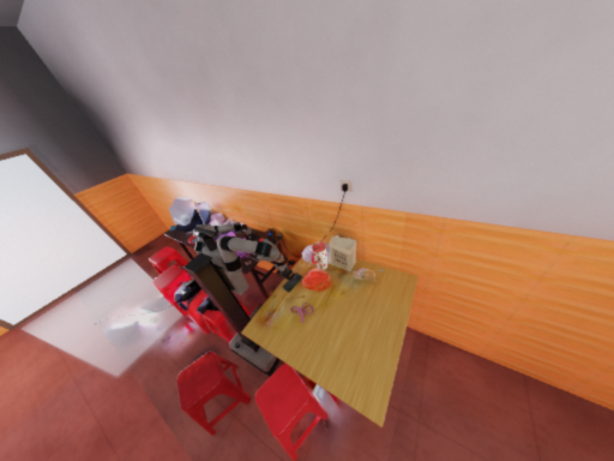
Pixel <233, 343> farther than the red stool at <280, 407> by? Measure in centimetres.
63 centimeters
Find the distance between pixel <176, 220> and the camera. Measure in centimetres.
264 centimeters
I want to know how far the orange plastic bag at <315, 281> is from the camera. Measure in centimetres.
151 centimeters
Range to pixel <315, 402>? Measure in centimetres.
130 centimeters
Please give distance of the orange plastic bag at <315, 281> from the red stool at <280, 407>. Measure in centimetres.
77 centimeters
the camera and pixel <212, 389> less than 300 centimeters apart?
yes
Pixel <345, 184> is how far from the camera? Measure in centimetres.
127 centimeters
Camera-to-pixel <288, 432> range? Measure in centimetres.
115 centimeters
